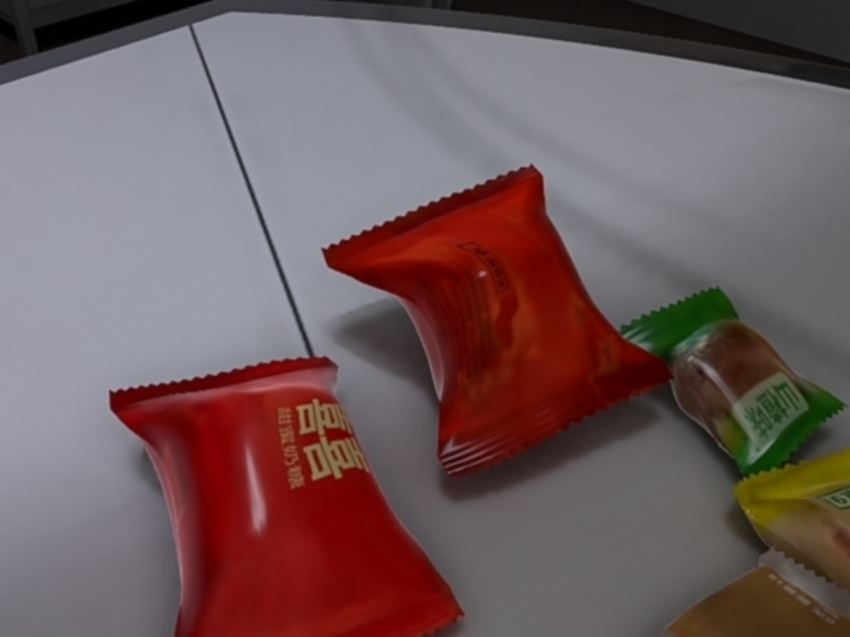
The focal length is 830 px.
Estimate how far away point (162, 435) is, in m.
0.14
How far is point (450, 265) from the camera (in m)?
0.15
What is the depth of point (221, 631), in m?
0.12
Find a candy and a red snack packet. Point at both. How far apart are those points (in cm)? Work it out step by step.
Candy: pixel (761, 383), depth ≈ 16.1 cm
Red snack packet: pixel (471, 248), depth ≈ 15.5 cm
Difference in the image plane ≈ 6.2 cm
Depth difference = 16.1 − 15.5 = 0.6 cm
Straight-line distance = √(difference in the image plane² + depth difference²) = √(6.2² + 0.6²) = 6.2 cm
